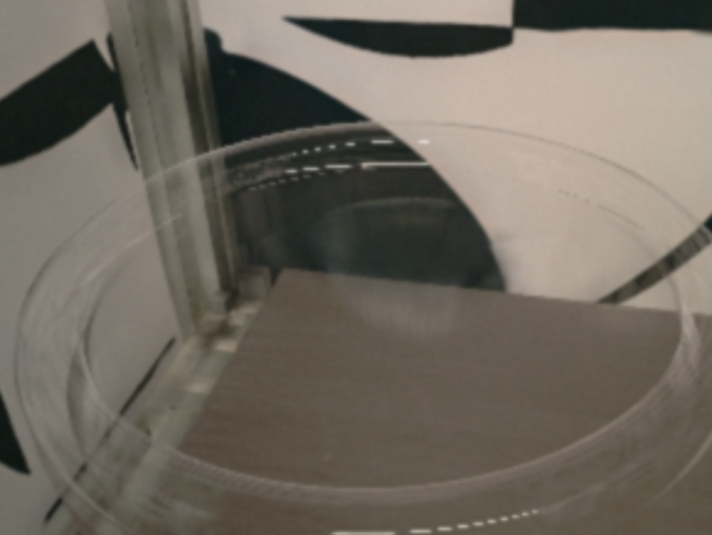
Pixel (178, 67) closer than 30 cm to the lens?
No
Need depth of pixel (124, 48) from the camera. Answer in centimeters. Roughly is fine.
41 cm
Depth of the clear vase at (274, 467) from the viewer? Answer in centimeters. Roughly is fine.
13 cm
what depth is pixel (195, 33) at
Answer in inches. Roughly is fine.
16 in
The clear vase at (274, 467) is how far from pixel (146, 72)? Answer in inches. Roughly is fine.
13 in
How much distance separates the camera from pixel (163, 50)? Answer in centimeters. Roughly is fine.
40 cm
